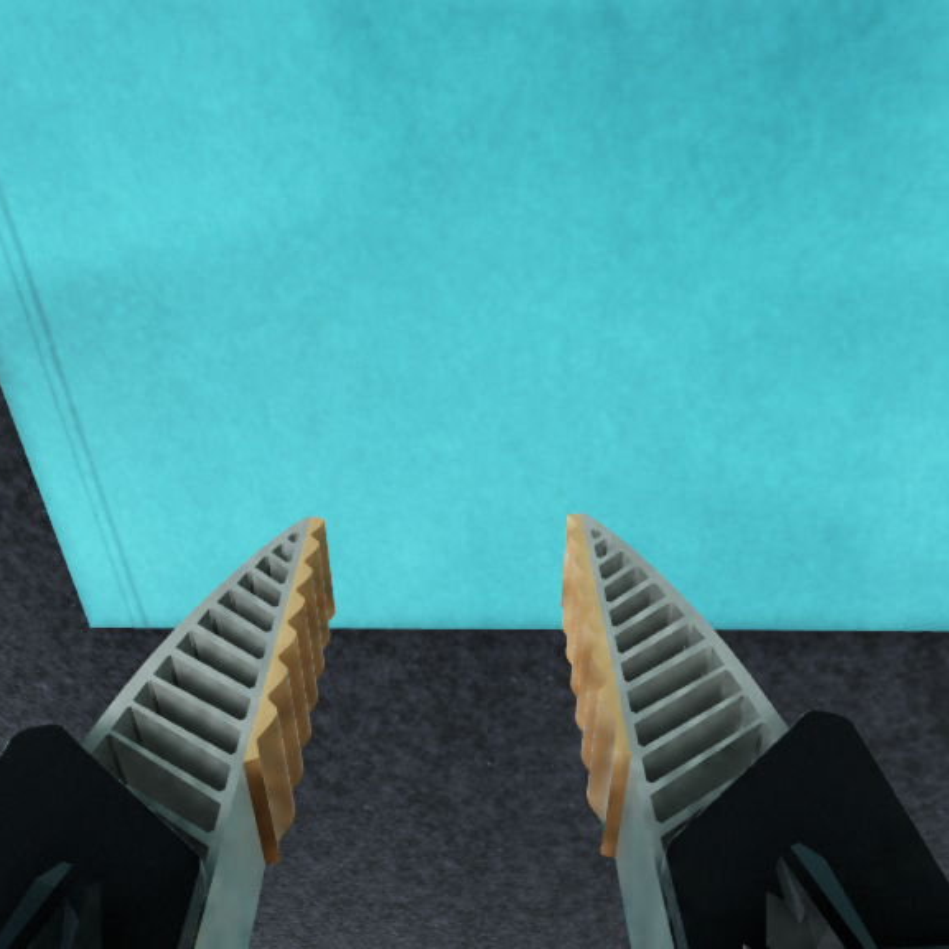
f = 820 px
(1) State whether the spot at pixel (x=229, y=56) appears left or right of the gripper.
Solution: left
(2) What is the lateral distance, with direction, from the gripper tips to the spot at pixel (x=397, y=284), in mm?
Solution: 10 mm to the left
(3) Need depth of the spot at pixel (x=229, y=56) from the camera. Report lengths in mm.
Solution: 158 mm
